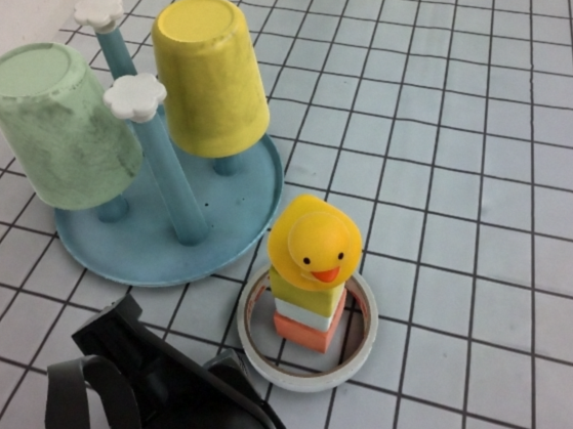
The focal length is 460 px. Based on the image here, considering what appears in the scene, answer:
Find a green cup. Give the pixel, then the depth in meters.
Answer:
[66, 116], 0.252 meters

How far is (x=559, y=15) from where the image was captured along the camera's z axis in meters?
0.488

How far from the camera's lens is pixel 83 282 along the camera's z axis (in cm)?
33.3

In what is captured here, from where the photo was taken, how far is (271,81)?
44.7cm

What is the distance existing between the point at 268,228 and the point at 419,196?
0.123 metres

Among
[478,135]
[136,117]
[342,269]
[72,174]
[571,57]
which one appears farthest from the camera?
[571,57]

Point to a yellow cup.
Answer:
(231, 88)

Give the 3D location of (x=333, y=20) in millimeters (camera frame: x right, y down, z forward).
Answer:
(51, -209, 498)

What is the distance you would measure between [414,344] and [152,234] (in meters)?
0.204

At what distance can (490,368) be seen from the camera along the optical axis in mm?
289

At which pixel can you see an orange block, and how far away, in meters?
(308, 340), 0.286 meters

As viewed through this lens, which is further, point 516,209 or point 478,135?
point 478,135

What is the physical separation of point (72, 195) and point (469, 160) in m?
0.304

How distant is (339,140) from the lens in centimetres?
40.0

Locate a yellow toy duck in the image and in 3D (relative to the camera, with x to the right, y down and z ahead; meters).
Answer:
(299, 233), at (0.006, 0.008, 0.194)

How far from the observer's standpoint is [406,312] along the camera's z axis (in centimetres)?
31.1

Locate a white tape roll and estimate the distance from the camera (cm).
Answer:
(286,383), 27.2 cm

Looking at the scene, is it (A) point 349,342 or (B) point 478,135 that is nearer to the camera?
(A) point 349,342

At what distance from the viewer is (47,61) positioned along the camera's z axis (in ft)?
0.847

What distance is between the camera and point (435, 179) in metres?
0.373

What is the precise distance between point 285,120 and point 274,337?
0.201 metres

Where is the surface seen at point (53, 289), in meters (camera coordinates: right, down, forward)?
(-0.168, 0.054, 0.330)
